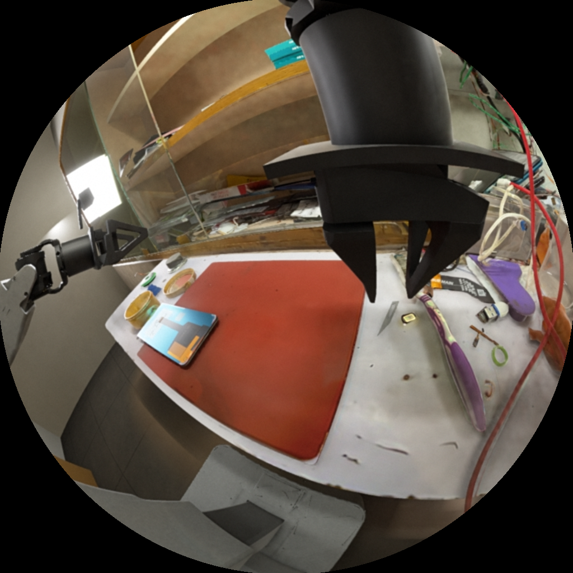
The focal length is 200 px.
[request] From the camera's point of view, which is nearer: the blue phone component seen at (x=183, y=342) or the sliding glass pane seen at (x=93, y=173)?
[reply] The blue phone component is nearer.
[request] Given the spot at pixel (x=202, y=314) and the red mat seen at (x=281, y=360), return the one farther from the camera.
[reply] Farther: the spot at pixel (x=202, y=314)
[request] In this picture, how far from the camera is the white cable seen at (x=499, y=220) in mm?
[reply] Approximately 98 millimetres.
